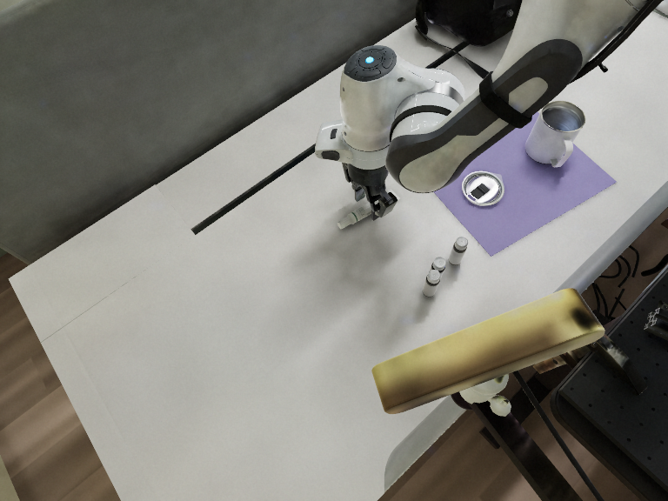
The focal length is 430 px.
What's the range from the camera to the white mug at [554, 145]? About 86.3 cm.
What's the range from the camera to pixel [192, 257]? About 87.1 cm.
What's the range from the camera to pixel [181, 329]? About 80.2 cm.
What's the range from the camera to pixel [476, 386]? About 36.4 cm.
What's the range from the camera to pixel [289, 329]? About 78.8 cm.
